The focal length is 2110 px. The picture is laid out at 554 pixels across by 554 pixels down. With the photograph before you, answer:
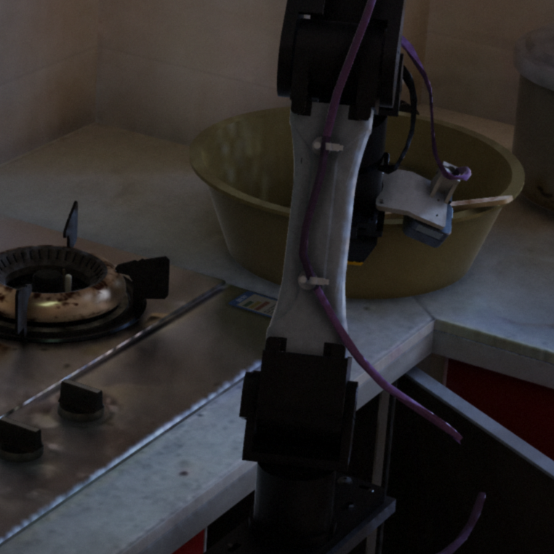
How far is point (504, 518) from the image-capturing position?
197.7 centimetres

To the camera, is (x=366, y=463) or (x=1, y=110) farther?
(x=1, y=110)

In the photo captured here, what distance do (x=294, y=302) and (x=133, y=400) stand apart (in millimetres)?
305

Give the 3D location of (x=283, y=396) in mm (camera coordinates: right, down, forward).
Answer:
(5, 92, 1618)

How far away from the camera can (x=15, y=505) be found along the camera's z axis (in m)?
1.70

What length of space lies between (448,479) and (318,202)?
0.51m

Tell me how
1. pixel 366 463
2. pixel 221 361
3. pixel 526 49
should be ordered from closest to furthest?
pixel 221 361
pixel 366 463
pixel 526 49

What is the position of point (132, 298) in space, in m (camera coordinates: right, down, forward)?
(-0.141, 0.021, 2.059)

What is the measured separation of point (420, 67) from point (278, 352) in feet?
1.26

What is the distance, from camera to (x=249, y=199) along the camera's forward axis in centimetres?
208.1

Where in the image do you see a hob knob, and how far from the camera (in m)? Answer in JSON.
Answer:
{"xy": [11, 433], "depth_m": 1.770}

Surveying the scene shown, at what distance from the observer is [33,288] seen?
206.3 centimetres

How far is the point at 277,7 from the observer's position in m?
2.38

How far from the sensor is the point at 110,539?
65.61 inches

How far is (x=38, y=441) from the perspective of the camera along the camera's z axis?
1.76 metres

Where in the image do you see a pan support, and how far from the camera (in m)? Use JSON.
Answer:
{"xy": [147, 285], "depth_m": 2.029}

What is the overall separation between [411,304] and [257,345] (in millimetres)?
200

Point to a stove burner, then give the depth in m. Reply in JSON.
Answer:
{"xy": [5, 268], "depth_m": 2.059}

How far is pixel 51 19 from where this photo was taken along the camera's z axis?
243.0 centimetres

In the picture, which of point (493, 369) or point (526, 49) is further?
point (526, 49)
